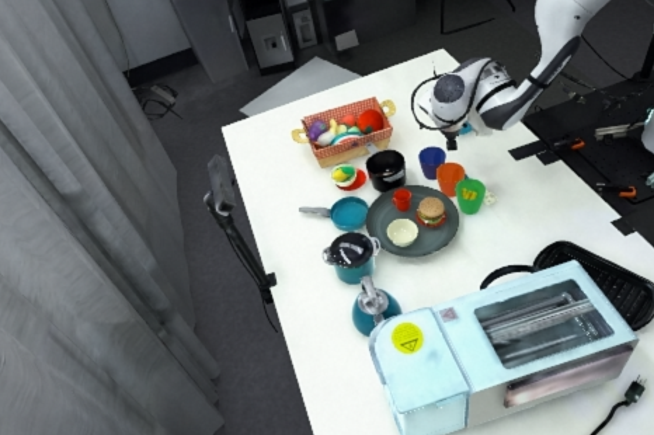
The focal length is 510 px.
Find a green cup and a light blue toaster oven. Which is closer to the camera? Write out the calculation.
Green cup: at (470, 185), depth ≈ 139.1 cm
Light blue toaster oven: at (418, 378), depth ≈ 91.1 cm
Compare the depths: 91.1 < 139.1
Closer: light blue toaster oven
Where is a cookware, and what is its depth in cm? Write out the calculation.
Location: (358, 253)
Edges: (330, 249), (372, 249)
Span in pixels = 372 - 330 = 42 px
True span ≈ 11.0 cm
Depth = focal length × true span / span in pixels = 510 × 11.0 / 42 = 133.6 cm
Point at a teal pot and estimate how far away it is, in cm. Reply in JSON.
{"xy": [368, 271], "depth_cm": 128.9}
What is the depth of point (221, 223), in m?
1.15
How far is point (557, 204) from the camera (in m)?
1.36
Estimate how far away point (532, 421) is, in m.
1.01
